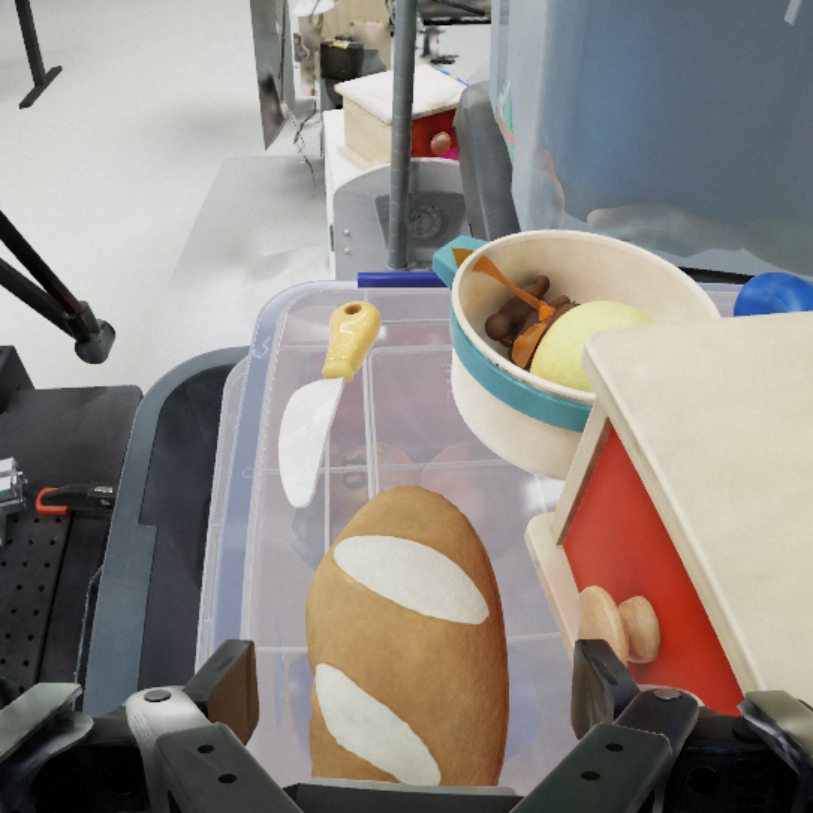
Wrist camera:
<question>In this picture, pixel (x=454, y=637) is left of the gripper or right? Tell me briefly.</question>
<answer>Pixel (x=454, y=637) lies to the gripper's right.</answer>
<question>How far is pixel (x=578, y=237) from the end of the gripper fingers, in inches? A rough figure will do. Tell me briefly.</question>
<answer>The separation between the fingertips and pixel (x=578, y=237) measures 10 inches.</answer>
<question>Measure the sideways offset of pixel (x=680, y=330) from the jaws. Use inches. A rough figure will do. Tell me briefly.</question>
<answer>To be in line with pixel (x=680, y=330), the fingertips should slide 3 inches to the right.</answer>
